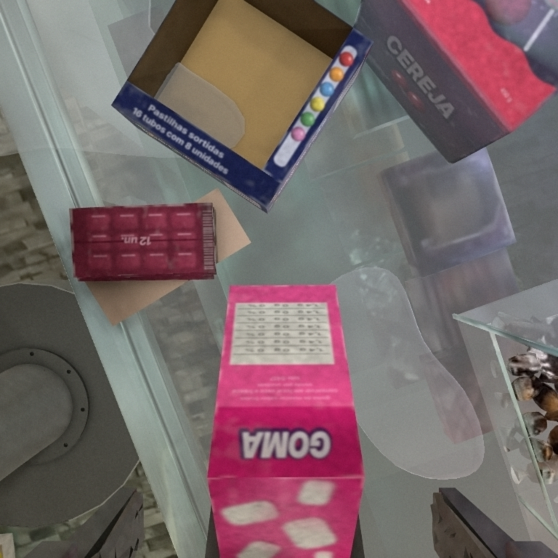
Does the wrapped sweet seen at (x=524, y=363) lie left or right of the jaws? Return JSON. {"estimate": "right"}
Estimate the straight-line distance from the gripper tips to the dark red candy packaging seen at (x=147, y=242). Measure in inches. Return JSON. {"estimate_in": 10.0}
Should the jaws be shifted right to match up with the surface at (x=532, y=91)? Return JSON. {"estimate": true}
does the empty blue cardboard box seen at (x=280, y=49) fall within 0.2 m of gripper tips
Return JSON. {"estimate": false}
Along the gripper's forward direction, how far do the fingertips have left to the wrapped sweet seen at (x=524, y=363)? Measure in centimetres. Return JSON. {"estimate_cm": 22.8}
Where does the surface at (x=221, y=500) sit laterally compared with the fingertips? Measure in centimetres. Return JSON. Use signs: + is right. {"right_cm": -2.3}
